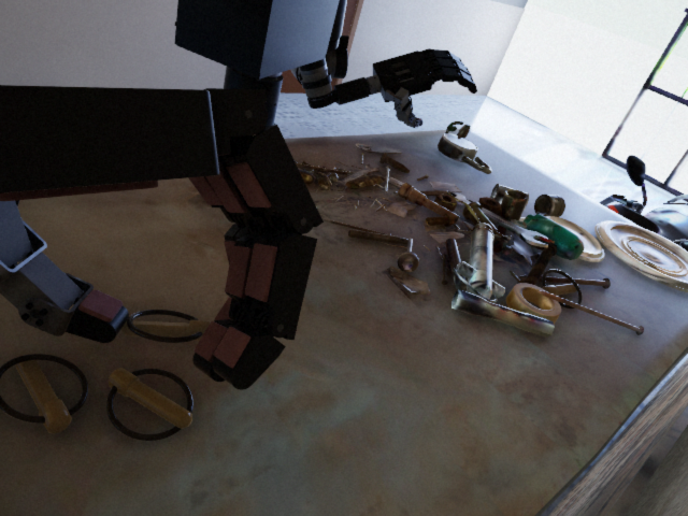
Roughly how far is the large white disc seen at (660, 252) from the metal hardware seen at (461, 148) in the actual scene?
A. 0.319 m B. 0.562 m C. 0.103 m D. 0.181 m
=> A
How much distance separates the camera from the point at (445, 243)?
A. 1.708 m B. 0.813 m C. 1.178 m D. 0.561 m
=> D
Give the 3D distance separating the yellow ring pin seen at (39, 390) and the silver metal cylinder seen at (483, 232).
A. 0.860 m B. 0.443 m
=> B
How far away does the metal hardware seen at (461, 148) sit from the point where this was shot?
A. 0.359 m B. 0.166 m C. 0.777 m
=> C
